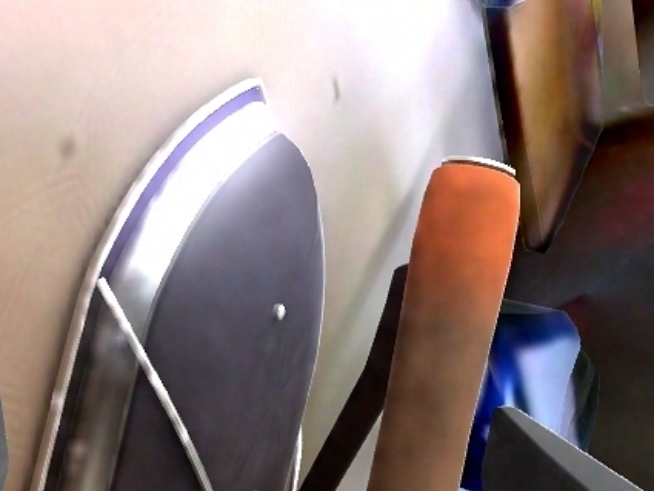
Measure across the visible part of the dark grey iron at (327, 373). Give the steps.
Actual size ≈ 15.0 cm
Edge pixels: (72, 320), (476, 404)
Apparent size = √((476 − 72)² + (404 − 320)²) = 413 px
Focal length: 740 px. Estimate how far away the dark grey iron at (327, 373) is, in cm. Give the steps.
Distance = focal length × actual size / apparent size = 740 × 15.0 / 413 = 26.9 cm
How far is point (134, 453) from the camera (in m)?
0.274
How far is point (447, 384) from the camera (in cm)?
26.0
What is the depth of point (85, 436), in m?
0.275
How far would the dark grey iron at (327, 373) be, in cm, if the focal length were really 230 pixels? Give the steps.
Distance = focal length × actual size / apparent size = 230 × 15.0 / 413 = 8.4 cm
